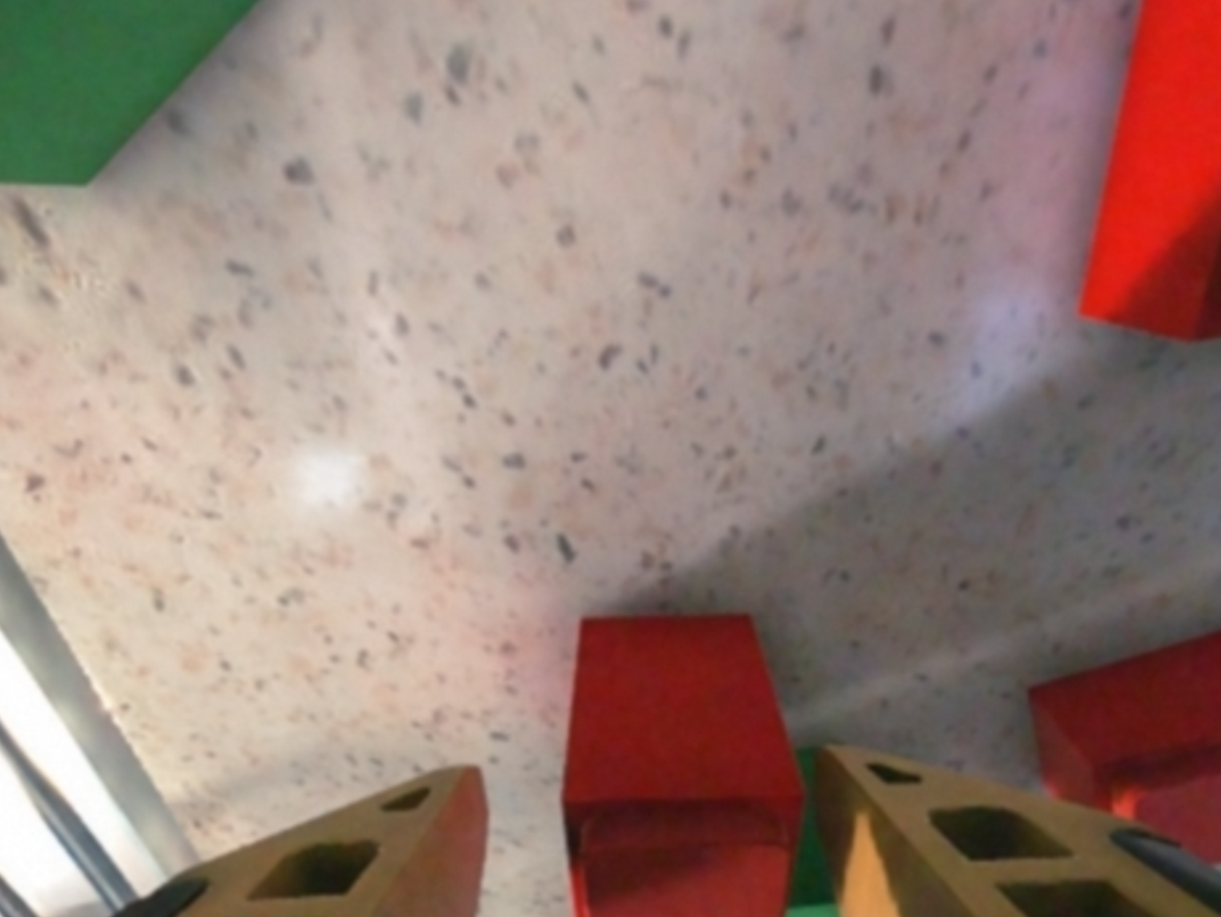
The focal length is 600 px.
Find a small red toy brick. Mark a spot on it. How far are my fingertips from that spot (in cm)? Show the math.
Where the fingertips would meet: at (644, 783), depth ≈ 9.3 cm
Small red toy brick: at (656, 735), depth ≈ 8.5 cm
Ahead = object depth - fingertip depth = 8.5 - 9.3 = -0.8 cm
Right of the fingertips ≈ 0.2 cm
Down from the fingertips ≈ -1.0 cm
Distance = √(ahead² + right² + down²) = √((-0.8)² + 0.2² + (-1.0)²) = 1.3 cm
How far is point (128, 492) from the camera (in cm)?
9.9
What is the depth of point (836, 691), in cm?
12.0
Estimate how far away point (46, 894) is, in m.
0.153
